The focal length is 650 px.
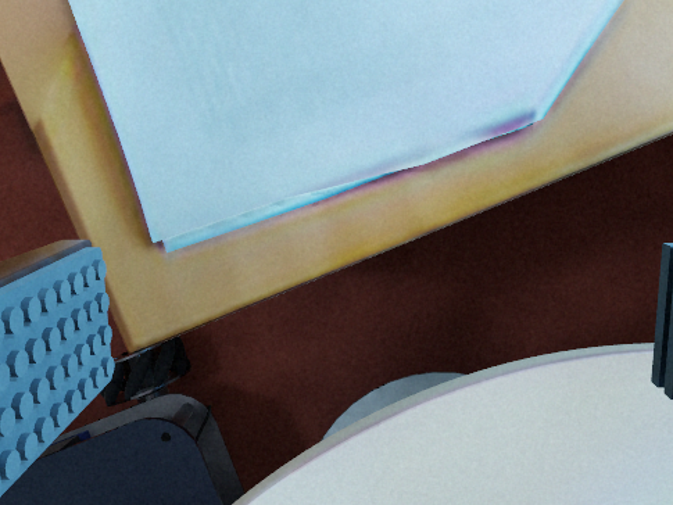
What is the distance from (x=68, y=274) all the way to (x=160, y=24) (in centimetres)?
32.8

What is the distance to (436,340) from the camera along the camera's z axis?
1107 mm

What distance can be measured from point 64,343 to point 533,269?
108.8 cm

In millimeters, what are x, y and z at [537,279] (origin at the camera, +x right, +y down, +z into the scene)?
(345, 46, 1110)

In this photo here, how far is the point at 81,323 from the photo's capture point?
0.297 feet

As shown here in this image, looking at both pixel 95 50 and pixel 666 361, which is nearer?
pixel 666 361

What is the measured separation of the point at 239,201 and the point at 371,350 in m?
0.757

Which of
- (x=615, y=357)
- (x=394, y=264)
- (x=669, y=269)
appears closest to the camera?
(x=669, y=269)

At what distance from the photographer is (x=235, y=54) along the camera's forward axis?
38.1cm

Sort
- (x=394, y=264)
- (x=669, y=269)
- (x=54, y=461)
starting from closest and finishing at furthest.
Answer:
(x=669, y=269), (x=54, y=461), (x=394, y=264)

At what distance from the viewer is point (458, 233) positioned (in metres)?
1.104

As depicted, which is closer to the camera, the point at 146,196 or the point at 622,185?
the point at 146,196

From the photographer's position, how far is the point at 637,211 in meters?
1.112

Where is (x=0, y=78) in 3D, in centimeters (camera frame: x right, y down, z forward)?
(-56.4, -29.2, 107.7)

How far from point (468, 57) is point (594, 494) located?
261 millimetres

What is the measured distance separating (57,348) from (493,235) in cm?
106.8

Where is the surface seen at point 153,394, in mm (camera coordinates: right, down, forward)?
(-280, 217, 988)

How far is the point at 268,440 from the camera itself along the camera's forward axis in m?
1.102

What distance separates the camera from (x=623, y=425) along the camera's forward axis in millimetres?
365

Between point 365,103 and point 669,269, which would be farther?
point 365,103

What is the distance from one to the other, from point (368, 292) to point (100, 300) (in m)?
1.010

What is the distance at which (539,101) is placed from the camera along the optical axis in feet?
1.256

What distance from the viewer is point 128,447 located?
2.710ft
